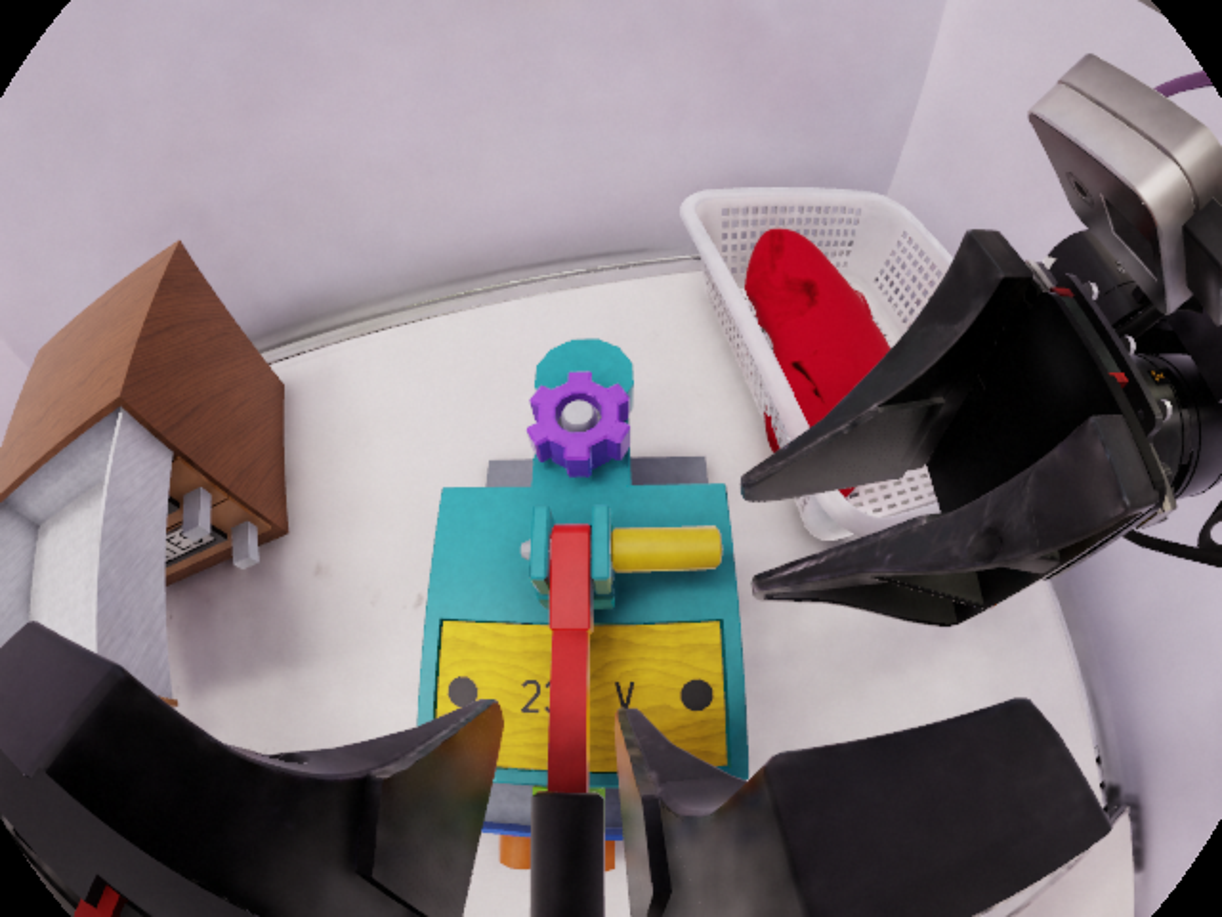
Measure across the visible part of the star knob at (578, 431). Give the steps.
True span ≈ 4.9 cm
Endpoints: (578, 373), (578, 477)
Apparent span = 477 - 373 = 104 px
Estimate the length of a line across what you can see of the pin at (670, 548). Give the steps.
True span ≈ 3.9 cm
Endpoints: (611, 550), (721, 547)
Apparent span = √((721 - 611)² + (550 - 547)²) = 110 px
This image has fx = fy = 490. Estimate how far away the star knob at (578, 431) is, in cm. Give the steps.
Depth = focal length · true span / apparent span = 490 · 4.9 / 104 = 23.1 cm
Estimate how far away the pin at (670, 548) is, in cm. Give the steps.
Depth = focal length · true span / apparent span = 490 · 3.9 / 110 = 17.4 cm
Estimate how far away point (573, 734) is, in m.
0.135
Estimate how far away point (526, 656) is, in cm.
18.4
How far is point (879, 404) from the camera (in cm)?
13.2
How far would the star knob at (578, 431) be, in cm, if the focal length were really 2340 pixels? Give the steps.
Depth = focal length · true span / apparent span = 2340 · 4.9 / 104 = 110.2 cm
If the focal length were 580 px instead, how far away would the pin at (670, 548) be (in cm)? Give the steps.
Depth = focal length · true span / apparent span = 580 · 3.9 / 110 = 20.6 cm
